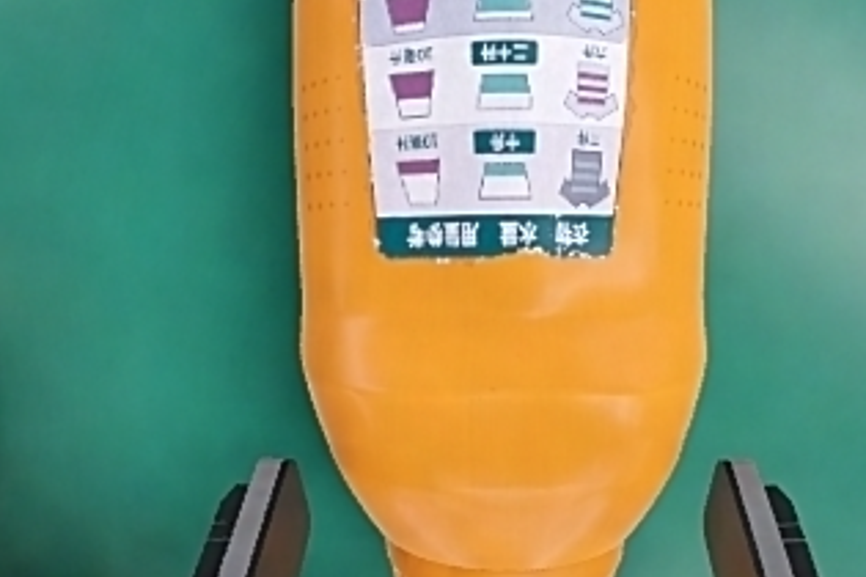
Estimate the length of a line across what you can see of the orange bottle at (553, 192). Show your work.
Real size: about 7.7 cm
Edges: (296, 192), (706, 192)
Apparent size = 706 - 296 = 410 px
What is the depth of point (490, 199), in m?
0.12
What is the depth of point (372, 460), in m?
0.12
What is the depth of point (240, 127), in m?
0.18
